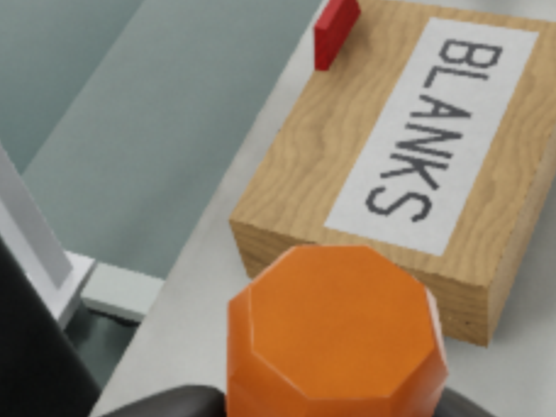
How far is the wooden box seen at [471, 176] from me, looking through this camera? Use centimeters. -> 40.4
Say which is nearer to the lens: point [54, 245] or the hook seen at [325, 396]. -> hook seen at [325, 396]
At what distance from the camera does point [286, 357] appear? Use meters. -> 0.090
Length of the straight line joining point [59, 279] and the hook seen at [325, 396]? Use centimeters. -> 140.1
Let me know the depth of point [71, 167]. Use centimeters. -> 172.9
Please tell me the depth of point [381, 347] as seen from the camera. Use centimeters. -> 9.1
